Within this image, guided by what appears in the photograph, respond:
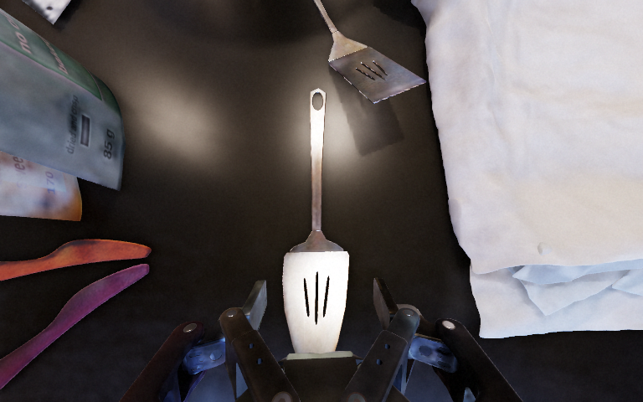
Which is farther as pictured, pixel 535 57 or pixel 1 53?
pixel 535 57

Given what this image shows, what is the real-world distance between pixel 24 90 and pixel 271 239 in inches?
7.55

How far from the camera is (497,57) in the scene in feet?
0.715

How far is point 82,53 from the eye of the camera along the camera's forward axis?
0.238m

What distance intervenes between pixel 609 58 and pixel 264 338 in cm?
45.6

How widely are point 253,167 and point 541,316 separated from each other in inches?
11.44

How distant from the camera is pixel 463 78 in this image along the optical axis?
205 mm

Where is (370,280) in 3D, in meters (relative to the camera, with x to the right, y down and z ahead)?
(0.045, 0.074, 0.196)

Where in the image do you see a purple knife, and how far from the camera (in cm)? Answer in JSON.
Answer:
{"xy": [85, 299], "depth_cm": 18.5}

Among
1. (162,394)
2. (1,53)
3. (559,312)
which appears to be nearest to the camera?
(162,394)

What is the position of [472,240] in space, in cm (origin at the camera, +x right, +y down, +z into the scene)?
(13.2, 3.5, 18.6)

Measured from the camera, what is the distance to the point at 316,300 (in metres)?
0.192

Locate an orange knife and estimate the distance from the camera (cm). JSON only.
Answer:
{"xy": [84, 251], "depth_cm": 19.3}

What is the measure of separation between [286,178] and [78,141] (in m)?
0.167

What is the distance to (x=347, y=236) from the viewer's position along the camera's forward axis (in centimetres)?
20.4

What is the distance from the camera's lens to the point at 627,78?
0.738 ft

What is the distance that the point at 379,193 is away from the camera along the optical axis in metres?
0.212

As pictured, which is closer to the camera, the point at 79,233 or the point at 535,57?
the point at 79,233

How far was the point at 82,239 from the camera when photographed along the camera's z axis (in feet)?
0.654
